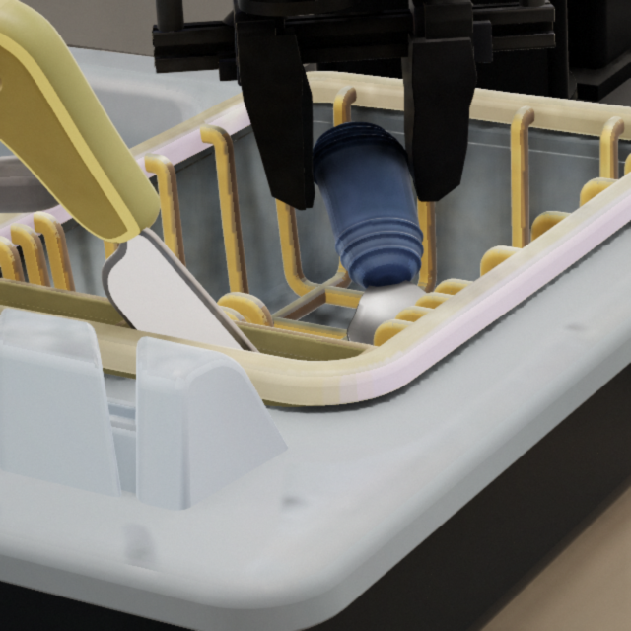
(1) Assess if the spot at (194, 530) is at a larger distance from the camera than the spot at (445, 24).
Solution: no
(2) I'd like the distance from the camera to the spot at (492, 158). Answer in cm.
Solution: 65.6
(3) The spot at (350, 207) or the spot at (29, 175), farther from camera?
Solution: spot at (350, 207)
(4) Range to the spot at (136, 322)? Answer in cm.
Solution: 51.8
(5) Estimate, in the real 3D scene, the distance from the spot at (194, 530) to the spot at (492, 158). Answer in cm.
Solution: 23.8
